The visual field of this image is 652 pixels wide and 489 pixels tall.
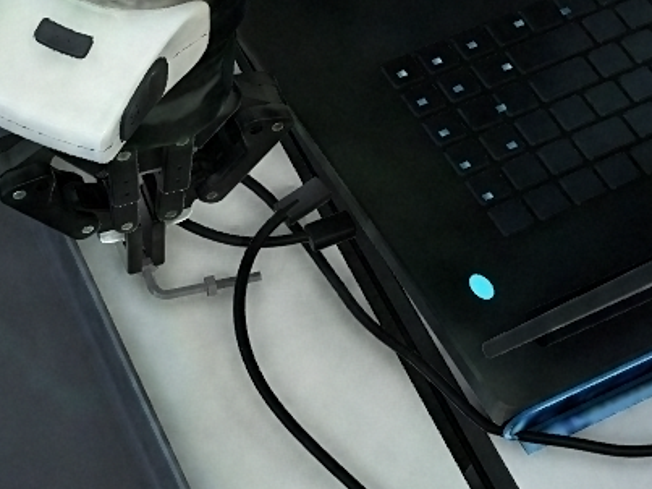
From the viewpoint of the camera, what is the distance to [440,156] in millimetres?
1044

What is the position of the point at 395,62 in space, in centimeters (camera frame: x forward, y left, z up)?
(107.2, -3.2, 8.4)

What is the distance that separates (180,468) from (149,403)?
33mm

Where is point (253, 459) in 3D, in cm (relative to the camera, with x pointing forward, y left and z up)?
(99.9, 3.1, -9.2)

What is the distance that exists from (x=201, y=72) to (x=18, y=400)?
19.0 cm

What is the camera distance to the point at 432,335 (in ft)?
3.343

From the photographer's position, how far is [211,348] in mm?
1028

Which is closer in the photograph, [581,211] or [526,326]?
[526,326]

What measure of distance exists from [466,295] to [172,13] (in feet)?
0.726

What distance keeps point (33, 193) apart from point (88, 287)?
69mm

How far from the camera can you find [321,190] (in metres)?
1.041

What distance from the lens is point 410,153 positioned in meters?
1.044

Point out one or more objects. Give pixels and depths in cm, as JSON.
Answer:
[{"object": "cable", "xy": [460, 399], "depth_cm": 99.6}, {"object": "hex key", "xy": [148, 272], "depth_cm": 103.9}]

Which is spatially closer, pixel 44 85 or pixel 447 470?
pixel 44 85

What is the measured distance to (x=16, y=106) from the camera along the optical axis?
0.836m

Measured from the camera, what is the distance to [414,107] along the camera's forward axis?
1057 millimetres

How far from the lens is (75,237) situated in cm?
99.3
